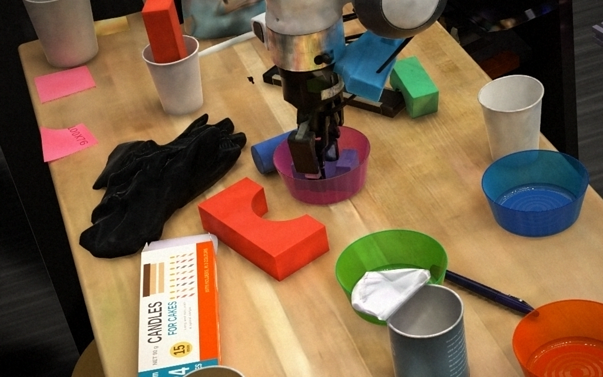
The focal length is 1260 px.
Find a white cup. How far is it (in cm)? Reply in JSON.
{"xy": [185, 75], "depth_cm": 169.5}
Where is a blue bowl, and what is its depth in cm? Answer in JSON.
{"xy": [512, 185], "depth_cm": 147.6}
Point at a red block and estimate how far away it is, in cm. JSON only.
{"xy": [285, 258], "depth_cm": 140.2}
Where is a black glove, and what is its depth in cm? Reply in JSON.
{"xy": [131, 222], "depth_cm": 149.8}
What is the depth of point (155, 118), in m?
1.738
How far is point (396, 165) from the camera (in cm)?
156.1
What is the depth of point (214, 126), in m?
1.651
